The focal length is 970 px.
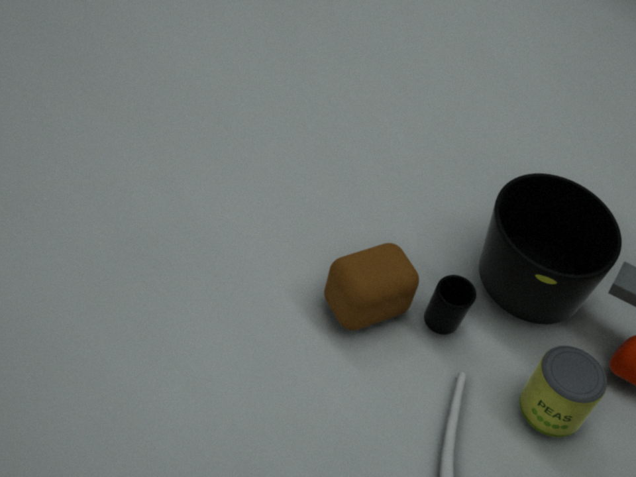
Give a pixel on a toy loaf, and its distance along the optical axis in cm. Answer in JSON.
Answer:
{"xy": [348, 285], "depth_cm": 67.6}

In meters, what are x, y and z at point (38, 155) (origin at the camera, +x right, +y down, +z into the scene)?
(-0.220, -0.066, 0.770)

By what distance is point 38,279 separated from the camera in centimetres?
69.6

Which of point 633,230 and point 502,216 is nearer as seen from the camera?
point 502,216

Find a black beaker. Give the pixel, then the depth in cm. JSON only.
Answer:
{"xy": [442, 313], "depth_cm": 69.5}

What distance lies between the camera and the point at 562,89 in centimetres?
91.9

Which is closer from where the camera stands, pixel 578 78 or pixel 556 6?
pixel 578 78

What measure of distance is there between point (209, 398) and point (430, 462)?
0.506 feet

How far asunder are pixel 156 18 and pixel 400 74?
0.23 metres

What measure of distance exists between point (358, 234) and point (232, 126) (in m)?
0.15

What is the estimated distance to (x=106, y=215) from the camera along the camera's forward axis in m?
0.74

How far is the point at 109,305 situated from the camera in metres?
0.69

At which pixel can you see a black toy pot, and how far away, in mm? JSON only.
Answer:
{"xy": [554, 231], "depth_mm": 774}

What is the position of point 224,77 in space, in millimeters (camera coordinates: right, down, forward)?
(-83, -142, 859)

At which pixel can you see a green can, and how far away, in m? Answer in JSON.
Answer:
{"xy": [554, 379], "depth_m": 0.644}

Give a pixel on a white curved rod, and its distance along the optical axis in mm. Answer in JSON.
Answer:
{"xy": [447, 454], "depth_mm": 645}

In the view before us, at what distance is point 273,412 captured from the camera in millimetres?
656

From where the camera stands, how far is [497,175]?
2.729ft

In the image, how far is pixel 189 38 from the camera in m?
0.89

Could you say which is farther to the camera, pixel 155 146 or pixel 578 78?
pixel 578 78

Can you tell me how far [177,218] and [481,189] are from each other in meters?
0.26

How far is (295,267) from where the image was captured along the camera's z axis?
737 millimetres
